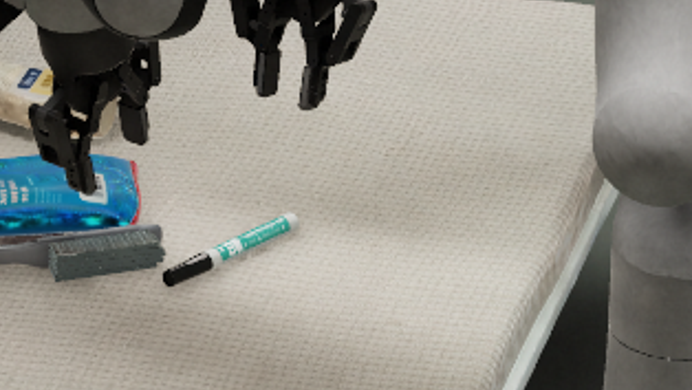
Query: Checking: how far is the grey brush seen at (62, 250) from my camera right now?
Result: about 4.19 m
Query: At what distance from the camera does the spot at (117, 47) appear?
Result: about 3.99 m
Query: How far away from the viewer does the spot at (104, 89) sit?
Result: about 4.03 m
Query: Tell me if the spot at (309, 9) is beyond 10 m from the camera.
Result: no
